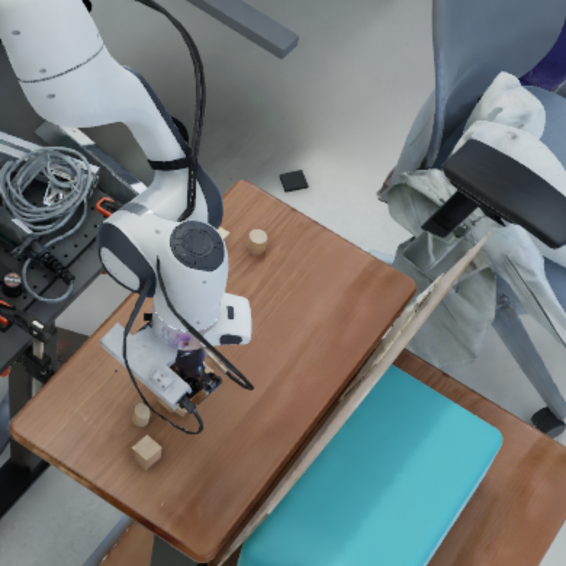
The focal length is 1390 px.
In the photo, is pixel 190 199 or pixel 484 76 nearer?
pixel 190 199

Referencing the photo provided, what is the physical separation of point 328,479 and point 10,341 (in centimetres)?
52.4

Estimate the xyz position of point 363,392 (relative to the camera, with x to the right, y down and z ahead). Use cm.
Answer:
(11.2, 15.2, 192.4)

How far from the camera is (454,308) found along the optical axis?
2.651 meters

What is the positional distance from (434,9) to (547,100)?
24.42 inches

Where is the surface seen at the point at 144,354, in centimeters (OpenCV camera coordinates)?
(-18.0, 9.3, 179.9)

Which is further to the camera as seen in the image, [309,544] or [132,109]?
[309,544]

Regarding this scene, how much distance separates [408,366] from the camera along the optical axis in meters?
2.284

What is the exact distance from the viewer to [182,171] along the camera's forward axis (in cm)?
178.5

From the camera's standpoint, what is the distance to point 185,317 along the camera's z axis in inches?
69.26

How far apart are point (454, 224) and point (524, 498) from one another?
1.720 feet

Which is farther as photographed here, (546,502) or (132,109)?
(546,502)

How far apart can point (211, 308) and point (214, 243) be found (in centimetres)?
9.3

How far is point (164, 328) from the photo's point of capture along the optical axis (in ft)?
5.874

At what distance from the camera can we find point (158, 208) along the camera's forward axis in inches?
69.39

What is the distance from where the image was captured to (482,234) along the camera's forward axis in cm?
248.9

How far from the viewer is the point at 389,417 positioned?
2.059m
